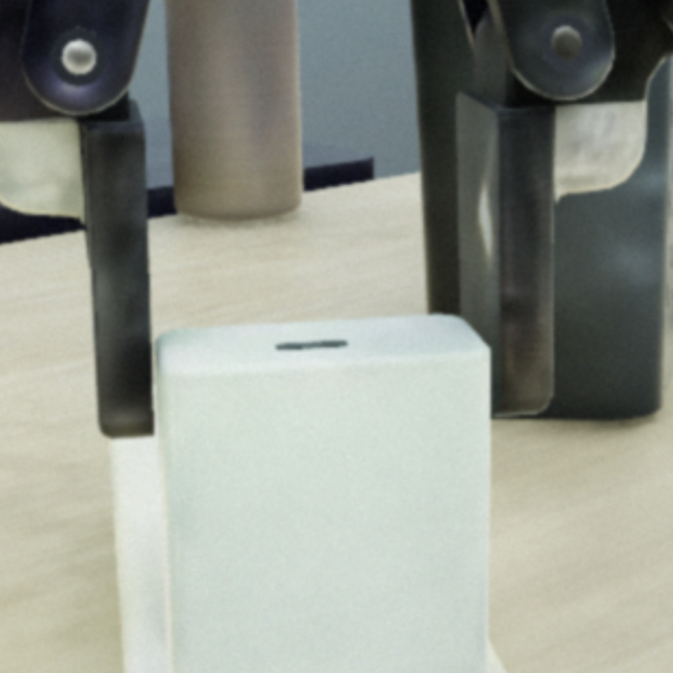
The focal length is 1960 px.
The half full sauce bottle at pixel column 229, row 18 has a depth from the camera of 696 mm.
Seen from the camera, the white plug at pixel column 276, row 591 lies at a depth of 225 mm.
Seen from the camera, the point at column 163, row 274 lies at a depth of 632 mm.
